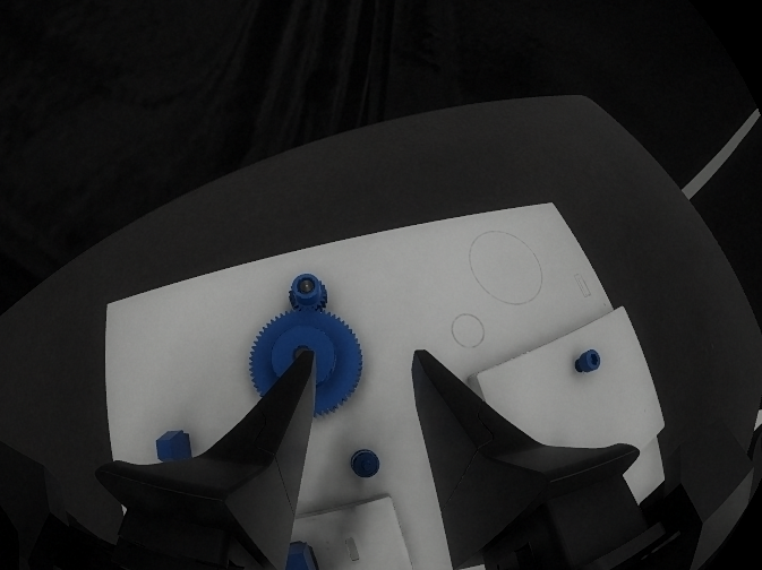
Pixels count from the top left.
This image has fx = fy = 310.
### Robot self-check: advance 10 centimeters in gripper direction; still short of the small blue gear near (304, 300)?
No

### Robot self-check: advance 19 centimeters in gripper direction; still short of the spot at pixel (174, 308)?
No

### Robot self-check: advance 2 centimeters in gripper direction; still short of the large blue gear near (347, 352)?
Yes

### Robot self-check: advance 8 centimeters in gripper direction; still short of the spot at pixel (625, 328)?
No

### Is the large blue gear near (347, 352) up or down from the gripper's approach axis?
Down

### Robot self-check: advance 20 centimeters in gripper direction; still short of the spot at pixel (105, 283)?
No

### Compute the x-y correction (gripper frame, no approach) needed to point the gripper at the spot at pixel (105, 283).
Left 20.5 centimeters and down 1.6 centimeters

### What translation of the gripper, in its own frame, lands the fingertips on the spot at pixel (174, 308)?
Left 12.1 centimeters, down 2.3 centimeters and forward 7.7 centimeters

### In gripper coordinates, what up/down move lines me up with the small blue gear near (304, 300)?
Down 1.0 centimeters

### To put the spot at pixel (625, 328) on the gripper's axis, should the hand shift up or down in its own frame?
Down

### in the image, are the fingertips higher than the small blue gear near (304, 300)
No

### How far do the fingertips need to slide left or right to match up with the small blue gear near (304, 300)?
Left 3.0 centimeters

